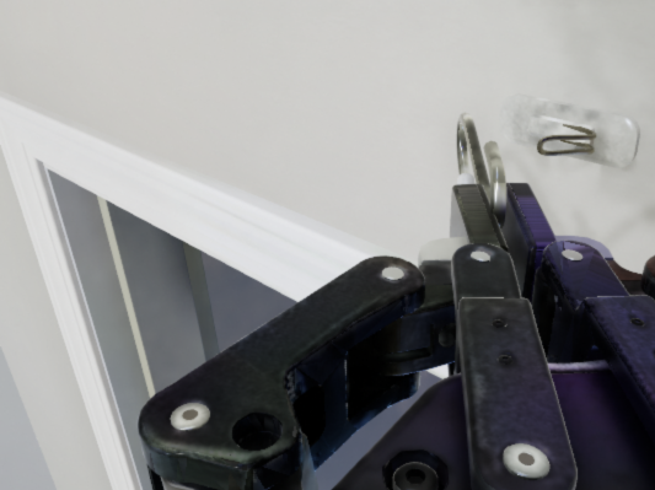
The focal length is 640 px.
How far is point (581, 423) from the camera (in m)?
0.09
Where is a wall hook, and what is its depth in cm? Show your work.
Pixel: (554, 130)
Edges: (499, 118), (637, 144)
Size in pixels = √((637 − 499)² + (144 − 118)²) = 140 px
Physical size ≈ 5.1 cm
Distance = focal length × physical size / size in pixels = 640 × 5.1 / 140 = 23.3 cm
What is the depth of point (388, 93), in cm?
27.4
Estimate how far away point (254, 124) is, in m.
0.35
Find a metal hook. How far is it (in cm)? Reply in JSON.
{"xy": [494, 166], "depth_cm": 14.9}
